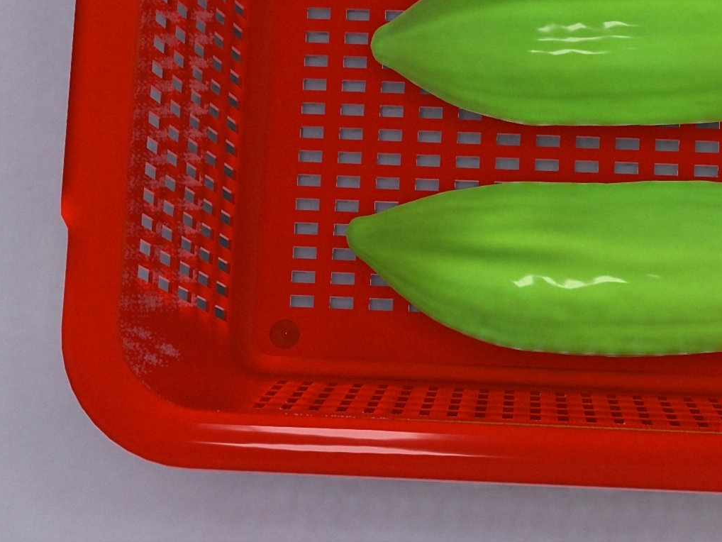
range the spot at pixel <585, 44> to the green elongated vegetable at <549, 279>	6.8 cm
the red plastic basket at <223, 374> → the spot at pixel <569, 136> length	12.8 cm
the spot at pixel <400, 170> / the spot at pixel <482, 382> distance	6.9 cm
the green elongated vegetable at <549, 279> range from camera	76.7 cm
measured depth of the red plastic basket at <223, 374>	78.7 cm
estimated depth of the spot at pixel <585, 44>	77.5 cm
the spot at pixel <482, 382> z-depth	80.8 cm
